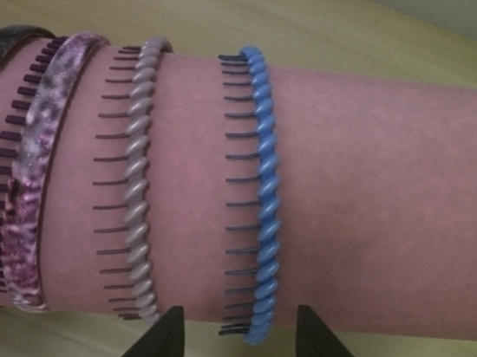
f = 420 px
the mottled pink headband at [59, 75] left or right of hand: Left.
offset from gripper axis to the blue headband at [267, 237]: Right by 8 millimeters, up by 11 millimeters.
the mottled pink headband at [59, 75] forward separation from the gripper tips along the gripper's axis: 53 millimeters.
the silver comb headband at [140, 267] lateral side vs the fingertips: Left.
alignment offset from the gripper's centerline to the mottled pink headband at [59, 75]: Left by 61 millimeters, up by 58 millimeters.
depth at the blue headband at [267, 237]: 134 millimeters.
